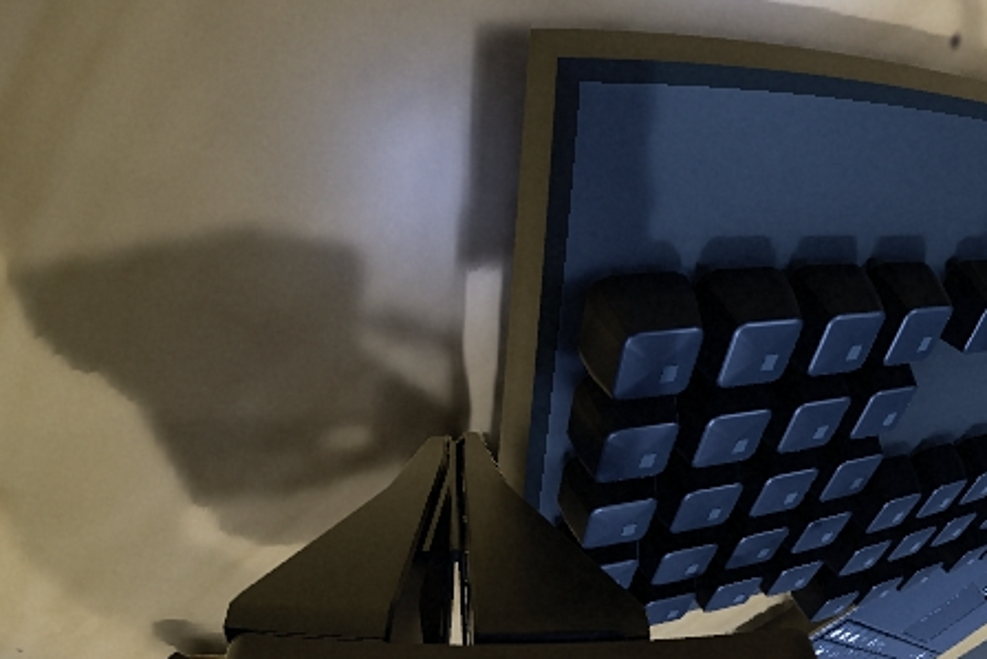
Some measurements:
[request] Estimate the distance from the camera to the spot at (x=441, y=426).
[reply] 157 mm
[request] Find the left/right offset of the spot at (x=441, y=426) relative to the tips of the gripper.
[reply] left 4 mm
